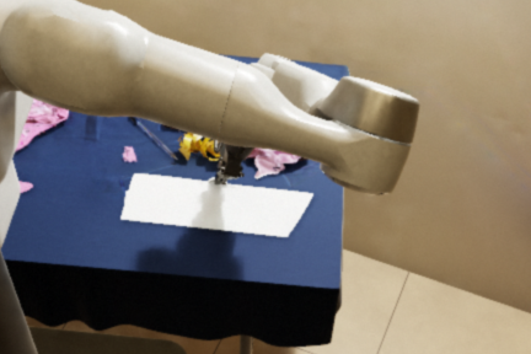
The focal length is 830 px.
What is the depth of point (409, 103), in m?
0.876
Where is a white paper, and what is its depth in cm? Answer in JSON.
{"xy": [278, 219], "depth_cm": 147.7}
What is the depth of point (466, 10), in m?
1.728
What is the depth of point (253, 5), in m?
1.916
